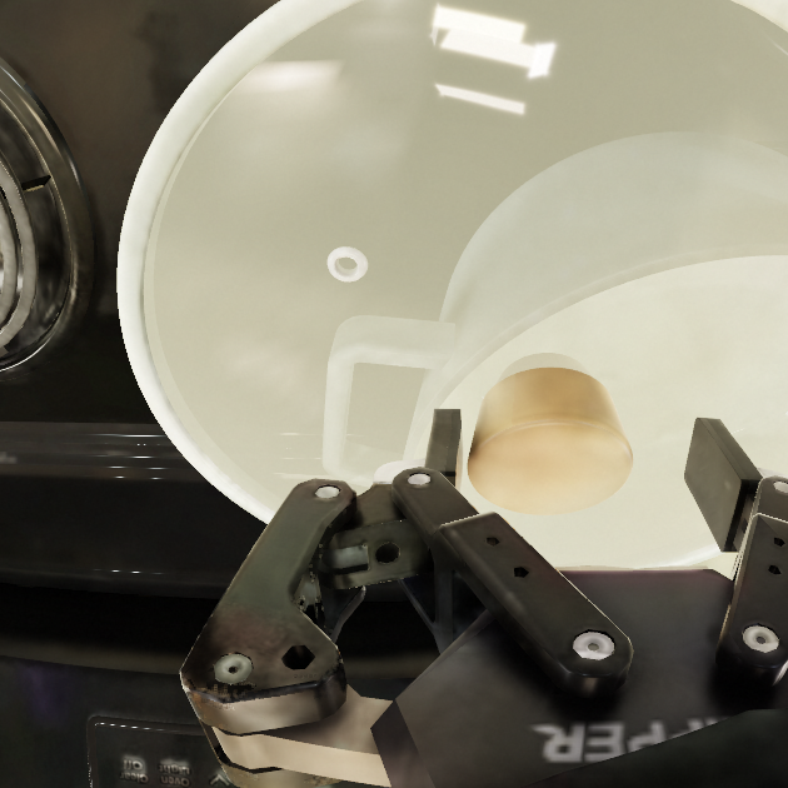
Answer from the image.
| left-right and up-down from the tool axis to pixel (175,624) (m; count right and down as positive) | [-0.199, +0.144] |
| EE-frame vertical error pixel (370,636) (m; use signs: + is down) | +0.157 |
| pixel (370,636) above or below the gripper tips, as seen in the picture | below |
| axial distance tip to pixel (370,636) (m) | 0.069 |
